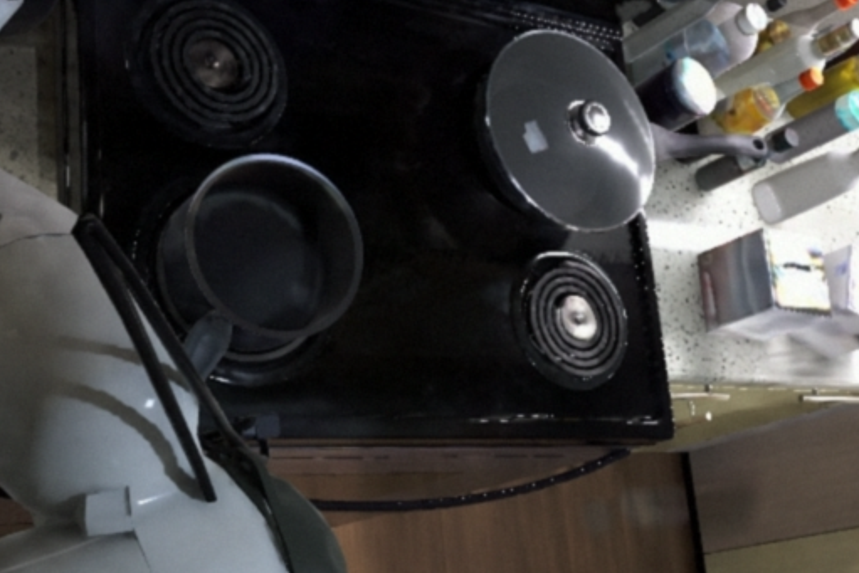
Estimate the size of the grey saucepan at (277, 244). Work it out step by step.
Actual span ≈ 20.2 cm
Opposite edges: (170, 290), (352, 212)
Span in pixels = sqrt((352 - 170)^2 + (290 - 212)^2) = 198 px
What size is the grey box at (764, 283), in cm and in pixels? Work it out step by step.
Actual span ≈ 17.3 cm
Opposite edges: (701, 292), (825, 275)
Span in pixels = sqrt((825 - 701)^2 + (292 - 275)^2) = 125 px
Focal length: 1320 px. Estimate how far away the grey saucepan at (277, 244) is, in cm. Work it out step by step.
Depth = focal length * actual span / span in pixels = 1320 * 20.2 / 198 = 134.7 cm
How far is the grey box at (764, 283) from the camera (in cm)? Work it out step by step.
Depth = focal length * actual span / span in pixels = 1320 * 17.3 / 125 = 182.7 cm
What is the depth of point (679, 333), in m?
1.825
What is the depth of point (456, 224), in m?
1.576
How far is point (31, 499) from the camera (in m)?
0.564
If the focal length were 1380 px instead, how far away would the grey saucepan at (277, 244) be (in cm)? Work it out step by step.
Depth = focal length * actual span / span in pixels = 1380 * 20.2 / 198 = 140.8 cm
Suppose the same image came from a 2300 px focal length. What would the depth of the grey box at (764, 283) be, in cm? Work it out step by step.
Depth = focal length * actual span / span in pixels = 2300 * 17.3 / 125 = 318.3 cm
